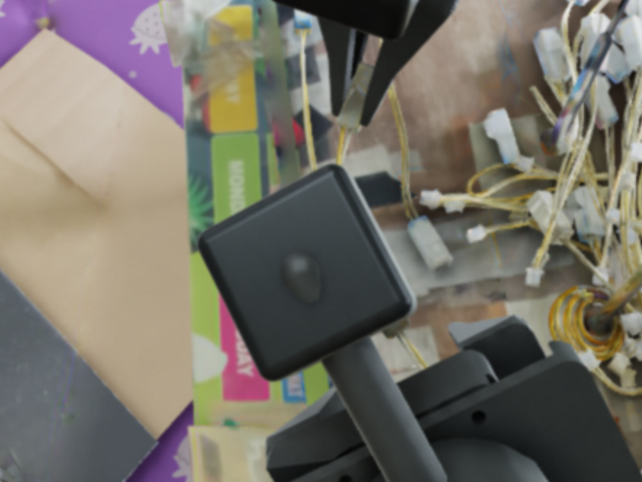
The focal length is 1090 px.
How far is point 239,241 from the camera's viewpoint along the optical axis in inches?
10.57

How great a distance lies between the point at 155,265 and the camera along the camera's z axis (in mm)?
820

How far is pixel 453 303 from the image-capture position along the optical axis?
20.33 inches

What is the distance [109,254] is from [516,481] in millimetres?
587

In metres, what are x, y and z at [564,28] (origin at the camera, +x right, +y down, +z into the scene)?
(0.119, -0.104, 0.550)

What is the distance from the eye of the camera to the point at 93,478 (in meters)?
0.758

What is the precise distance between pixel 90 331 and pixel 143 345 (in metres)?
0.042

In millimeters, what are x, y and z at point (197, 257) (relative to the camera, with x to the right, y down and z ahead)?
(-63, 8, 555)

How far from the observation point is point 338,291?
0.264 meters

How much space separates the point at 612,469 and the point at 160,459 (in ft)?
1.740

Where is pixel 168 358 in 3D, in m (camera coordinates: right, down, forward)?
(-0.112, 0.086, 0.794)

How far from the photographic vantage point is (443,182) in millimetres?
536

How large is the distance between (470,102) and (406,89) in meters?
0.032

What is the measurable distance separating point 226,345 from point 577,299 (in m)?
0.168

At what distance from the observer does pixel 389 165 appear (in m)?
0.538

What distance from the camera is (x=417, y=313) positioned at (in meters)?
0.514

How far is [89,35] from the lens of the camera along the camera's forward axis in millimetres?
897
